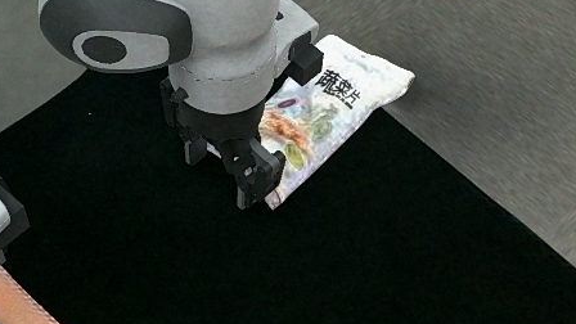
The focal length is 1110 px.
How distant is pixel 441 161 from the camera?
3.665 feet

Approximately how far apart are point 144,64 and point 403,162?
14.52 inches

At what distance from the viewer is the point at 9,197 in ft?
2.359

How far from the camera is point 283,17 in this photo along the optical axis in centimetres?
93.2

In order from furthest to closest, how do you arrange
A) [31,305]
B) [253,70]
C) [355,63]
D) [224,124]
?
[355,63]
[31,305]
[224,124]
[253,70]

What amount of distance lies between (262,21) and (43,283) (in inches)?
14.03

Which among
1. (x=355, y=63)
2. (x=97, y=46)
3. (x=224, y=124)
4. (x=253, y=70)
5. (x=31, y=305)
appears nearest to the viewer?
(x=97, y=46)

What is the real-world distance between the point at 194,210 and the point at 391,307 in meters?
0.212

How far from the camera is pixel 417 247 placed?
1.062 m

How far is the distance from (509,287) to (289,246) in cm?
21.4

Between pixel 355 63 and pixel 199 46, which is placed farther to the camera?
pixel 355 63

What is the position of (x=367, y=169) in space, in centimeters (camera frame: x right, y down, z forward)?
(7.9, 0.7, 110.7)

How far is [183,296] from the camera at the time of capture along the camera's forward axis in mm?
1023

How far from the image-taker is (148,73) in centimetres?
115.6

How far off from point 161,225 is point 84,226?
0.072m

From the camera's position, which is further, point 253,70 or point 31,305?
point 31,305

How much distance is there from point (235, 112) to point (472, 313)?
1.006 ft

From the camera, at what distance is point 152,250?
41.21 inches

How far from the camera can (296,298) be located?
40.43 inches

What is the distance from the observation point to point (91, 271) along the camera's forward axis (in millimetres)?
1031

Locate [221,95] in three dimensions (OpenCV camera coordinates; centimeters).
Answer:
(-5.3, -5.3, 88.5)

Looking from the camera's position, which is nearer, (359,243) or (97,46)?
(97,46)

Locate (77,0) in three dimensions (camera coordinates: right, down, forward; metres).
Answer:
(-0.148, -0.113, 0.789)
